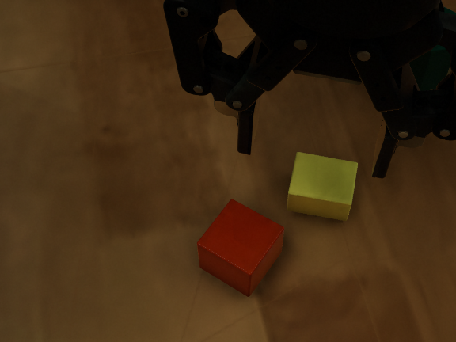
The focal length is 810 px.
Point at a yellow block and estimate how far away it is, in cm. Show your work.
Position in the image: (320, 184)
Opposite edges: (290, 180), (353, 192)
Span in pixels = sqrt((353 - 290)^2 + (192 - 180)^2) = 64 px
Physical span: about 3.4 cm
Depth = focal length * physical span / span in pixels = 810 * 3.4 / 64 = 43.0 cm
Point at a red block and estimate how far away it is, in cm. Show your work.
Position in the image: (240, 241)
Opposite edges: (219, 279), (259, 213)
Span in pixels = sqrt((259 - 219)^2 + (279 - 213)^2) = 77 px
Physical span: about 4.0 cm
Depth = focal length * physical span / span in pixels = 810 * 4.0 / 77 = 42.1 cm
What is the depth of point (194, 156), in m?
0.466
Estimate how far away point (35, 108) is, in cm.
47.8
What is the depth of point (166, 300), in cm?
41.6
